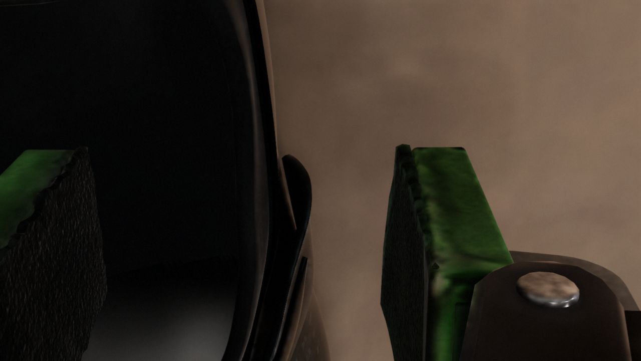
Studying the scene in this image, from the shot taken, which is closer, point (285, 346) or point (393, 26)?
point (285, 346)

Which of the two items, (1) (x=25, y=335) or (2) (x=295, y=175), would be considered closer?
(1) (x=25, y=335)

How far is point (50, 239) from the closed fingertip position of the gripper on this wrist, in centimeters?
2.9

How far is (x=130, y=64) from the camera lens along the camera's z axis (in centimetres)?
14.7

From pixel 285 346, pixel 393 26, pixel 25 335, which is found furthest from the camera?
pixel 393 26

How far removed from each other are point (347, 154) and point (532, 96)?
0.051 m

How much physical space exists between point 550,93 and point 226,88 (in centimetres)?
9.6

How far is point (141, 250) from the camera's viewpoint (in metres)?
0.173

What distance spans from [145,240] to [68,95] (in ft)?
0.128

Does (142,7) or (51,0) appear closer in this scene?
(51,0)

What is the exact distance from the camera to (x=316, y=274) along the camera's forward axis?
209mm

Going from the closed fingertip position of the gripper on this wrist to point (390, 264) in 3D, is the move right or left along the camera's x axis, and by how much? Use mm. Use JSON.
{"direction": "right", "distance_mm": 20}

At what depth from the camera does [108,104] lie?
15.2 cm

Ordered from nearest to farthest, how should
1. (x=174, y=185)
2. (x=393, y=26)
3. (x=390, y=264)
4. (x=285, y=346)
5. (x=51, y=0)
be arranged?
(x=51, y=0), (x=390, y=264), (x=285, y=346), (x=174, y=185), (x=393, y=26)

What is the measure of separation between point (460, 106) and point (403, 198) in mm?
108

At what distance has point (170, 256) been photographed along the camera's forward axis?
17.6cm

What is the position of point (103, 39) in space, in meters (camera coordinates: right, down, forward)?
(-0.042, -0.027, 0.145)

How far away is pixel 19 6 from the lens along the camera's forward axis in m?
0.140

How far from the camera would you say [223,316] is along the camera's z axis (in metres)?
0.189

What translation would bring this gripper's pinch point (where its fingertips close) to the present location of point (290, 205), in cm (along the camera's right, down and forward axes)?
(0.3, 0.2, 9.2)

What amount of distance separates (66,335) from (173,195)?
0.248 ft

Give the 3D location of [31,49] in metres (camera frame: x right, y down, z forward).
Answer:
(-0.055, -0.025, 0.144)

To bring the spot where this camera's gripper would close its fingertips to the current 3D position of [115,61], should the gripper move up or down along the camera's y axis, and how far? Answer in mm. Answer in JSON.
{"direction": "up", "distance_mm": 28}

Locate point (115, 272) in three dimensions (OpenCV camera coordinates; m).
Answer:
(-0.048, 0.021, 0.175)

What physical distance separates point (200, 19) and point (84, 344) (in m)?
0.066

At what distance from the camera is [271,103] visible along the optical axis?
4.45 inches

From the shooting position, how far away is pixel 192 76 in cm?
14.5
